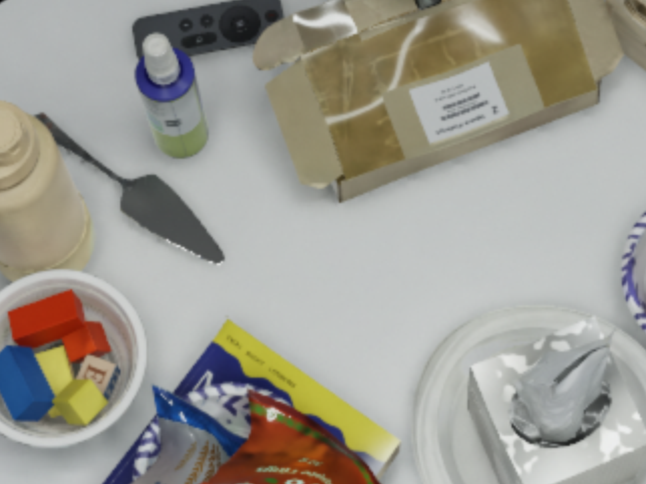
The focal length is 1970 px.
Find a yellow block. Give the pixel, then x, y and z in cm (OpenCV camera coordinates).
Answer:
(85,404), at (-19.9, 13.6, 167.3)

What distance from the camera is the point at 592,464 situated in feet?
5.115

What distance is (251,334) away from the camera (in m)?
1.749

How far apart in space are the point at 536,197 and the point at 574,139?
0.223 feet

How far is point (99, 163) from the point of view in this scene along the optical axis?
1801 mm

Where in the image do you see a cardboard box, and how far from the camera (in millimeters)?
(352, 101), 1730 millimeters

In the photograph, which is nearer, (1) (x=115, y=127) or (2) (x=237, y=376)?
(2) (x=237, y=376)

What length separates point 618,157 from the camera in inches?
70.41

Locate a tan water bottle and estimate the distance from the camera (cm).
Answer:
[61,227], 167.5 cm

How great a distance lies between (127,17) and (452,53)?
12.85 inches

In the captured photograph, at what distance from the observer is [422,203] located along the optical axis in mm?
1783

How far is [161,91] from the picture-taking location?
1679 millimetres

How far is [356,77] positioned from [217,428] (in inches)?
13.11

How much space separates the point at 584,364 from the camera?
4.844 ft

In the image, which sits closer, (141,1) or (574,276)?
(574,276)

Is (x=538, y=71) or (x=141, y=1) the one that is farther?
(x=141, y=1)

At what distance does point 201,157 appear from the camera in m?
1.809

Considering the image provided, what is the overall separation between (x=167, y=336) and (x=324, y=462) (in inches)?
9.52

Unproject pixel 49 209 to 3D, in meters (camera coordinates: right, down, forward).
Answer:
(-0.224, -0.027, 1.630)

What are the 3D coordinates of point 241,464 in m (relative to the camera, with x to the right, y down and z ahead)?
(-0.065, 0.179, 1.599)
